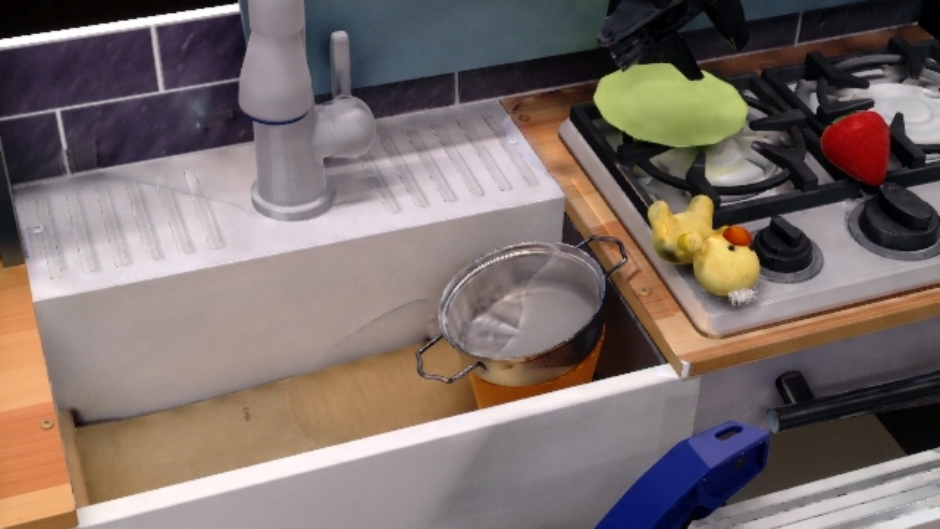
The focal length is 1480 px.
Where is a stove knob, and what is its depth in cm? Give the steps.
Position in the image: (795, 253)
Edge pixels: (761, 229), (804, 268)
Span in the image = √((804 - 761)² + (268 - 229)²) = 58 px
True span ≈ 3.3 cm
Distance = focal length · true span / span in the image = 1480 · 3.3 / 58 = 84.2 cm
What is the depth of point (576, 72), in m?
1.004
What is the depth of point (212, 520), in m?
0.745
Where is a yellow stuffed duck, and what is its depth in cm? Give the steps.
Position in the image: (688, 232)
Edge pixels: (652, 205), (757, 278)
Span in the image = √((757 - 652)² + (278 - 205)²) = 128 px
True span ≈ 7.0 cm
Distance = focal length · true span / span in the image = 1480 · 7.0 / 128 = 80.9 cm
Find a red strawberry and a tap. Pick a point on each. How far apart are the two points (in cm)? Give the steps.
Red strawberry: pixel (865, 150), depth ≈ 87.5 cm
Tap: pixel (351, 116), depth ≈ 87.2 cm
Offset in the image plane ≈ 30.5 cm
Depth offset = 87.5 - 87.2 = 0.3 cm
Total distance = √(offset in the image plane² + depth offset²) = √(30.5² + 0.3²) = 30.5 cm
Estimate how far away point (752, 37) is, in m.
1.040
